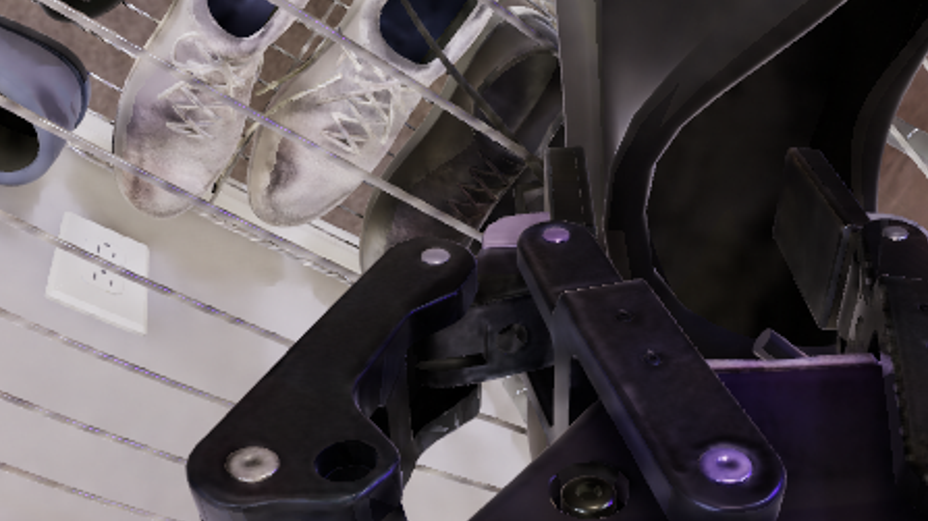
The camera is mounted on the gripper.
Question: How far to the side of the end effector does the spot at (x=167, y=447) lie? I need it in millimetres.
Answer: left by 244 mm

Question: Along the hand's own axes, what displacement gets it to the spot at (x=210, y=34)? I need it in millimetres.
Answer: left by 242 mm, down by 45 mm, forward by 351 mm

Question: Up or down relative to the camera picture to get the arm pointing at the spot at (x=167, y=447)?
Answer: down

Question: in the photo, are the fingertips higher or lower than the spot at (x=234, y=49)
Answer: lower

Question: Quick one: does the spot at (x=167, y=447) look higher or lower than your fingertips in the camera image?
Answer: lower

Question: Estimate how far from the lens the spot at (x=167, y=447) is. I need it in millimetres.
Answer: approx. 437 mm

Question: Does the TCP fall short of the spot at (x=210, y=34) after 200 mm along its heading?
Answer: yes

